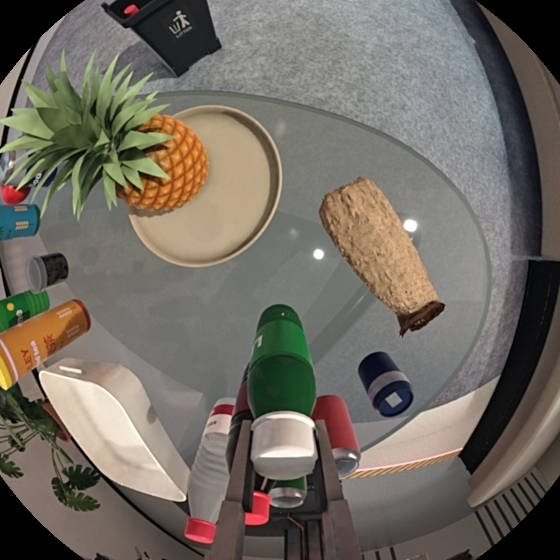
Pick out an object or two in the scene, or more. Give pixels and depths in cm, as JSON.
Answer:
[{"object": "small green bottle", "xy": [272, 392], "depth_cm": 11.1}, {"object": "off-white open container", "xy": [98, 425], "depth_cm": 37.5}, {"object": "potted green plant", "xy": [58, 427], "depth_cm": 65.7}, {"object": "orange container", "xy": [35, 343], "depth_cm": 18.3}, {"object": "short dark container", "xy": [57, 264], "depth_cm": 26.3}, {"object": "orange pineapple", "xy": [151, 178], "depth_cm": 15.5}]

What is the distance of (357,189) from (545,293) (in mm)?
1111

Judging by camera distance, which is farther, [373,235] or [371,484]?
[371,484]

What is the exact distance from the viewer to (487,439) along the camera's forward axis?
72.7 cm

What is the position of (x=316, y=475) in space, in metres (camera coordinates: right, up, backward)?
(0.015, -0.080, -0.073)

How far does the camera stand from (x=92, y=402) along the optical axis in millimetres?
355

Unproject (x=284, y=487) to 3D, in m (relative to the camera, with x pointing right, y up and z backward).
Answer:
(0.005, -0.271, -0.224)

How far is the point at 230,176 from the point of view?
25.6 cm

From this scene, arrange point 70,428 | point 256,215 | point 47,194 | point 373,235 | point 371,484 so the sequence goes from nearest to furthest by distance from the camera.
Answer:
point 47,194
point 373,235
point 256,215
point 70,428
point 371,484

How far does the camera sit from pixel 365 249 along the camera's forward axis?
0.772 ft

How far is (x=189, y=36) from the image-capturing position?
14.82 inches

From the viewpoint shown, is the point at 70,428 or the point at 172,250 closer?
the point at 172,250

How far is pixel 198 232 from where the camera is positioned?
0.27m

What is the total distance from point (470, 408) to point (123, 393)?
1.46 metres

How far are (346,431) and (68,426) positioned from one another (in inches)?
22.45

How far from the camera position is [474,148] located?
0.56 metres

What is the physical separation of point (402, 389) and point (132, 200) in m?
0.33

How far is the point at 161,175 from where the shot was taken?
0.463ft
